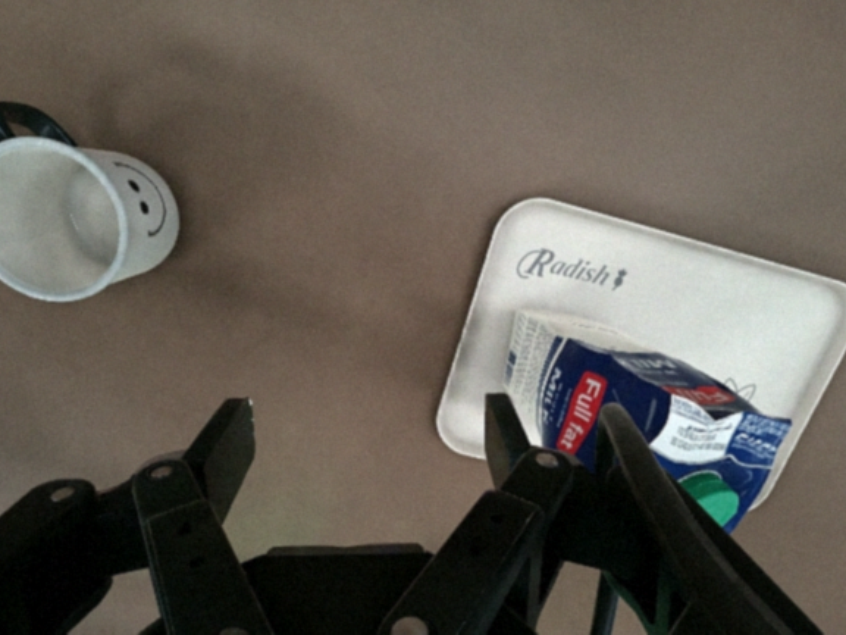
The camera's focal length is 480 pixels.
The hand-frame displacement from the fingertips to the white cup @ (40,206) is 9.6 inches left, 2.3 inches up and 7.7 inches forward.
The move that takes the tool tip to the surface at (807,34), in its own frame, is 11.8 inches right, 6.9 inches up and 9.3 inches forward.
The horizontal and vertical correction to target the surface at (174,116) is 6.2 inches left and 4.7 inches up.
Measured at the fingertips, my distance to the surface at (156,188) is 10.4 inches.
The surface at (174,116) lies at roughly 13.9 inches from the camera.
